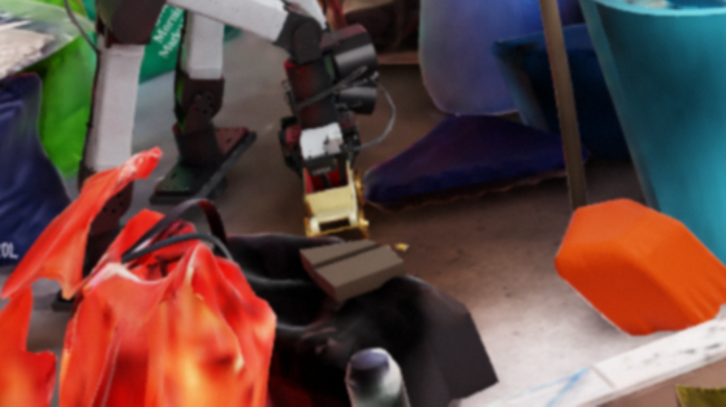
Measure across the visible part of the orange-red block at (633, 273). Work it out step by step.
Physical size ≈ 15.9 cm
Edges: (597, 311), (683, 224)
Size in pixels = √((683 - 597)² + (311 - 224)²) = 122 px
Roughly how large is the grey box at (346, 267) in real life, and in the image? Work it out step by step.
Physical size ≈ 11.0 cm
Edges: (312, 279), (394, 251)
Size in pixels = √((394 - 312)² + (279 - 251)²) = 87 px
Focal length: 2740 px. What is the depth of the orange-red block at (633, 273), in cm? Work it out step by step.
Distance from the camera = focal length × physical size / size in pixels = 2740 × 15.9 / 122 = 357.1 cm
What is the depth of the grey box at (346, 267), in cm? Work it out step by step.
Distance from the camera = focal length × physical size / size in pixels = 2740 × 11.0 / 87 = 346.4 cm
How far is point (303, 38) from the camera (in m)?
3.833
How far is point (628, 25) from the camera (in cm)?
352.1
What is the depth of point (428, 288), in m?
3.461
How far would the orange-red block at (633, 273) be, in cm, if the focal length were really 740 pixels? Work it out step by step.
Distance from the camera = focal length × physical size / size in pixels = 740 × 15.9 / 122 = 96.4 cm
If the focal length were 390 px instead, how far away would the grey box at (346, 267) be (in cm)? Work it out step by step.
Distance from the camera = focal length × physical size / size in pixels = 390 × 11.0 / 87 = 49.3 cm
